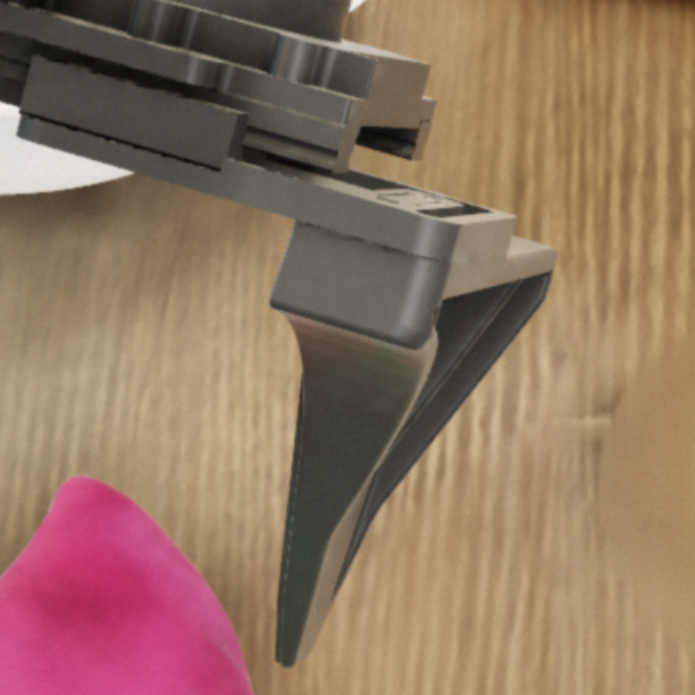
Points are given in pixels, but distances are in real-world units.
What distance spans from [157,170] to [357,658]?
0.204 meters

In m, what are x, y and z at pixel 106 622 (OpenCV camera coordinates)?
(-0.043, 0.049, 0.494)

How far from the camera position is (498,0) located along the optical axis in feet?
2.206

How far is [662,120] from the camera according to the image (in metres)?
0.645

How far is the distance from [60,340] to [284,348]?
0.049m

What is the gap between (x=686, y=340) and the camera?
59.9cm

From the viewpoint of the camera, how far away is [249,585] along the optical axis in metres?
0.552

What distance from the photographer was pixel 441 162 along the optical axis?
0.634m

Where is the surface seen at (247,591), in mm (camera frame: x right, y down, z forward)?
(-20, 49, 551)

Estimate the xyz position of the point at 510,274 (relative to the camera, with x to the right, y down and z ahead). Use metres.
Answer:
(0.024, -0.011, 0.403)

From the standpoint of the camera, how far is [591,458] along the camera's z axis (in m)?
0.576

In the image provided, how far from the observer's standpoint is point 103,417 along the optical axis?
0.580m

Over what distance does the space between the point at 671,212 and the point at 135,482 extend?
14.4 cm

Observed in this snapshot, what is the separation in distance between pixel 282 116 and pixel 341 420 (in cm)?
5.7

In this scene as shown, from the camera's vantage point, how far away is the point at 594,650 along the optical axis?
0.543 metres

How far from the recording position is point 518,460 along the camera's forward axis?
22.65 inches

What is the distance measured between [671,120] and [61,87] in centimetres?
30.8
